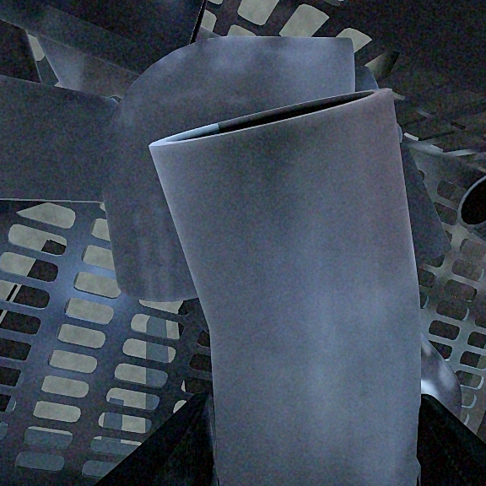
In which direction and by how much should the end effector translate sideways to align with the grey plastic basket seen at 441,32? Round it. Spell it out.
right: four centimetres
